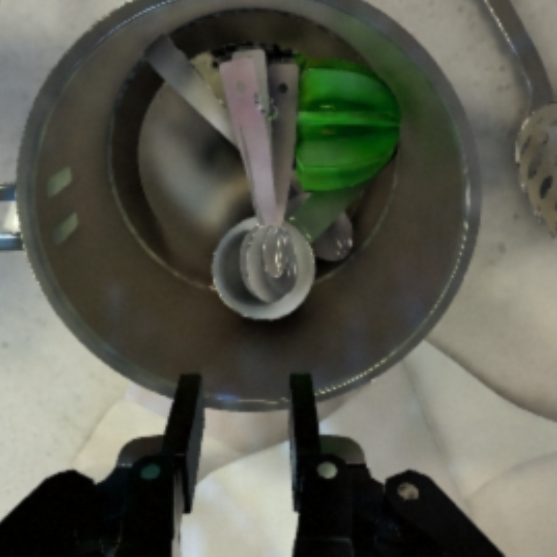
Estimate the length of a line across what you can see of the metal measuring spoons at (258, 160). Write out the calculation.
Actual size ≈ 13.1 cm
Edges: (258, 50), (258, 298)
Size in pixels = 298 - 50 = 248 px
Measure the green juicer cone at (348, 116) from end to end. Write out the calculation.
Actual size ≈ 5.7 cm
Edges: (348, 62), (348, 186)
Size in pixels = 186 - 62 = 124 px
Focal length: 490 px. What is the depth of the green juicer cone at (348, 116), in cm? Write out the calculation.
Distance = focal length × actual size / size in pixels = 490 × 5.7 / 124 = 22.5 cm
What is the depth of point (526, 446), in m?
0.358
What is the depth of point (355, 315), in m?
0.250
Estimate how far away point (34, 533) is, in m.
0.106
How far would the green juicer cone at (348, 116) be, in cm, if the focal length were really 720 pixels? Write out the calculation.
Distance = focal length × actual size / size in pixels = 720 × 5.7 / 124 = 33.1 cm
